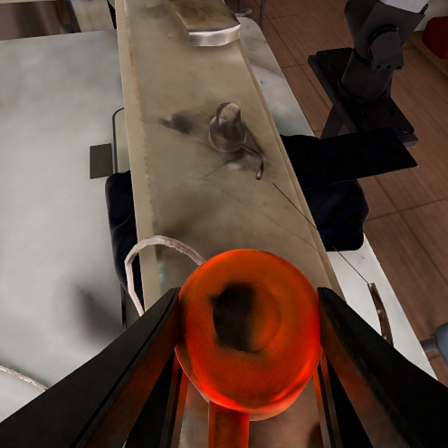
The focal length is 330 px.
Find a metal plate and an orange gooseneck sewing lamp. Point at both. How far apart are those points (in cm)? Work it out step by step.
Metal plate: at (183, 4), depth: about 21.1 cm
Orange gooseneck sewing lamp: at (265, 319), depth: about 8.4 cm
Difference across the image: about 15.2 cm
Depth difference = 21.1 - 8.4 = 12.7 cm
Total distance = sqrt(difference across the image^2 + depth difference^2) = sqrt(15.2^2 + 12.7^2) = 19.8 cm
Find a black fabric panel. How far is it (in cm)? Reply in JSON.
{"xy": [354, 147], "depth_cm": 35.8}
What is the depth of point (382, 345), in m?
0.06
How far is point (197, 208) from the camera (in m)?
0.14
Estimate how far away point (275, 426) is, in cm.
9.9
